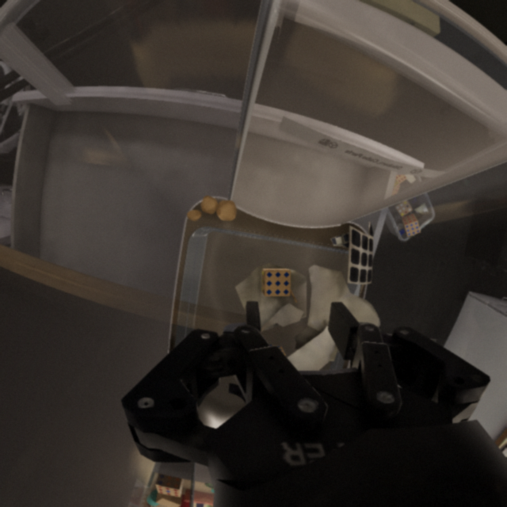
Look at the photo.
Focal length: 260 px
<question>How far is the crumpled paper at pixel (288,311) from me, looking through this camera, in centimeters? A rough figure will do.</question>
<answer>That's 31 centimeters.</answer>
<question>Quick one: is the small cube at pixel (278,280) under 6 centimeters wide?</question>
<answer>Yep.</answer>
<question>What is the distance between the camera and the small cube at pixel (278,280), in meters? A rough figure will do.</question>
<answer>The depth is 0.28 meters.</answer>
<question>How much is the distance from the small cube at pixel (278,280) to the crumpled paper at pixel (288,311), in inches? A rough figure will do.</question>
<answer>About 2 inches apart.</answer>
